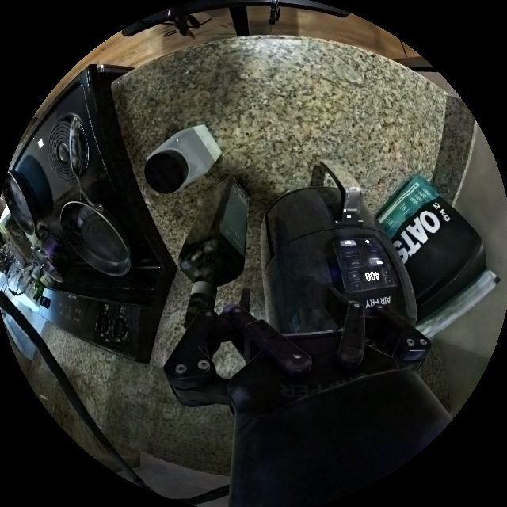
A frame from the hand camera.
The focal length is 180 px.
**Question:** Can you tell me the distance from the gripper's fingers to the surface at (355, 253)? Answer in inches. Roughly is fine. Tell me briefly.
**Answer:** The surface at (355, 253) sits 4 inches from the gripper's fingertips.

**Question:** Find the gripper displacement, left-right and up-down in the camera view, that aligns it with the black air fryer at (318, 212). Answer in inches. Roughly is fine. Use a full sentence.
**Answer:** The planar move that aligns the end effector with the black air fryer at (318, 212) is 3 inches to the right and 3 inches up.

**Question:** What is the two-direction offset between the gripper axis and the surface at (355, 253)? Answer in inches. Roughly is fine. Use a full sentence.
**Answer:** Move the gripper 4 inches to the right and 1 inch up.

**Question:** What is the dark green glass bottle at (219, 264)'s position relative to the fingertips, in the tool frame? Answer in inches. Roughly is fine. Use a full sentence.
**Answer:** The fingertips will meet the dark green glass bottle at (219, 264) after a gripper-frame move of 3 inches to the left, 1 inch up and 2 inches forward.

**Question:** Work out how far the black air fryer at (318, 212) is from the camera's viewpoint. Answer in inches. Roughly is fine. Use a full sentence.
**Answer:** In camera coordinates, the black air fryer at (318, 212) has a depth of 11 inches.

